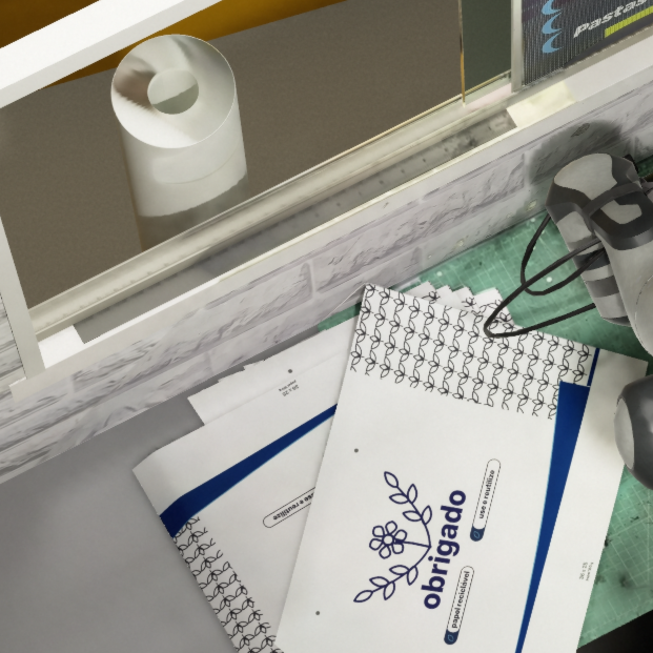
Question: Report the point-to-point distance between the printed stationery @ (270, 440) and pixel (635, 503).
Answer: 0.41 m

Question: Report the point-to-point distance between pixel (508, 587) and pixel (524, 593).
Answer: 0.02 m

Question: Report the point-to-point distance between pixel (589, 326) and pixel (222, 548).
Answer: 0.48 m

